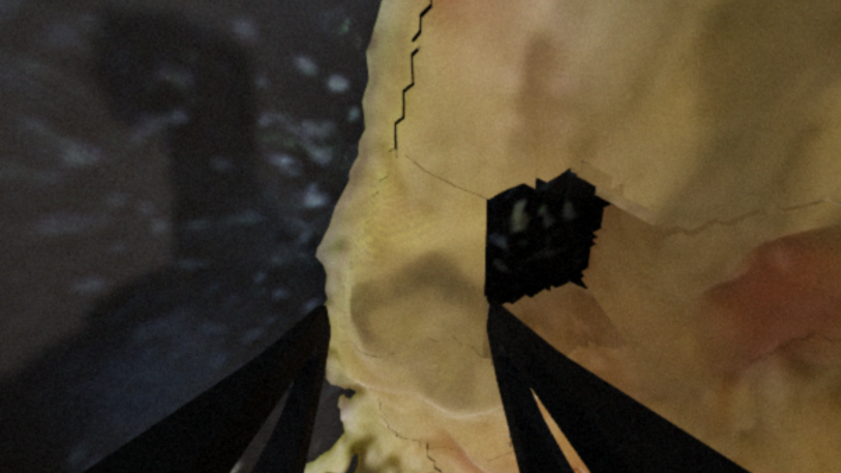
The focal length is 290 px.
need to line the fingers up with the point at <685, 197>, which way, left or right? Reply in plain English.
With respect to the fingers, the point at <685, 197> is located on the right.
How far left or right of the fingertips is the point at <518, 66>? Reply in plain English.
The side-to-side move that centers the gripper on the point at <518, 66> is 1.3 inches right.
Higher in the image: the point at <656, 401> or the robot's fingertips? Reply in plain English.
The robot's fingertips are higher in the image.
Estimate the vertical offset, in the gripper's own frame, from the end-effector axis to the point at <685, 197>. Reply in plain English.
In gripper coordinates, the vertical delta from the gripper's pointing axis to the point at <685, 197> is 1.9 inches up.
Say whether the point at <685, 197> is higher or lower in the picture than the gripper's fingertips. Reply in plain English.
The point at <685, 197> is higher in the picture.
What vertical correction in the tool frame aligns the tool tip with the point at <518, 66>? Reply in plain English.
Aligning the fingers with the point at <518, 66>, as seen in the wrist camera, takes a vertical move of 3.3 inches up.
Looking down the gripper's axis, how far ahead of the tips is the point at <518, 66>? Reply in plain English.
For the fingertips to be even with the point at <518, 66>, the arm must advance 0.7 inches.
